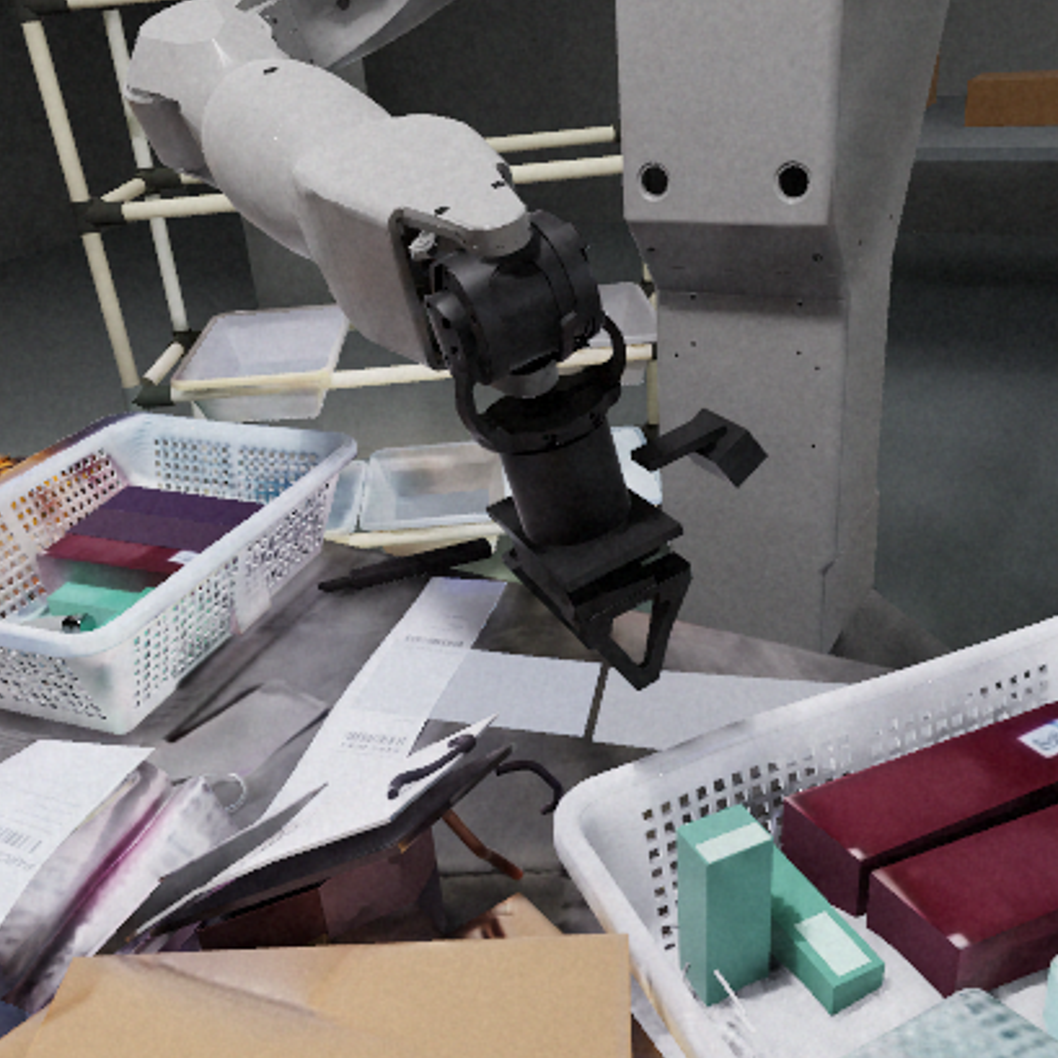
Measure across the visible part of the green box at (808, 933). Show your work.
Actual size ~ 3.9 cm
Opposite edges: (779, 962), (835, 909)
Size in pixels = sqrt((835 - 779)**2 + (962 - 909)**2) = 77 px
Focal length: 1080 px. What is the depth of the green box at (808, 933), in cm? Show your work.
Depth = focal length * actual size / size in pixels = 1080 * 3.9 / 77 = 54.7 cm
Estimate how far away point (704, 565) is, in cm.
112.5
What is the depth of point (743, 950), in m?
0.533
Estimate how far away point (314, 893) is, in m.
0.496
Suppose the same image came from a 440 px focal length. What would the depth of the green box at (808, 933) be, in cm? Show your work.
Depth = focal length * actual size / size in pixels = 440 * 3.9 / 77 = 22.3 cm
